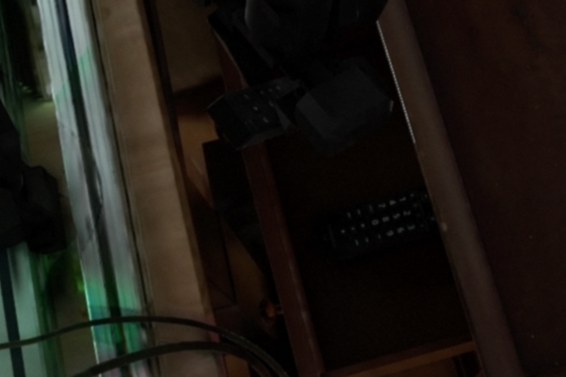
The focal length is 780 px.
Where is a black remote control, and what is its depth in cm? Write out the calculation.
Pixel: (359, 219)
Opposite edges: (367, 201), (381, 249)
Size in pixels = sqrt((381 - 367)^2 + (249 - 201)^2) = 50 px
Actual size: about 5.0 cm
Distance = focal length * actual size / size in pixels = 780 * 5.0 / 50 = 78.0 cm
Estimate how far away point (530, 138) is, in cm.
64.7
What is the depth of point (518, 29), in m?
0.668
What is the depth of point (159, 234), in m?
0.603
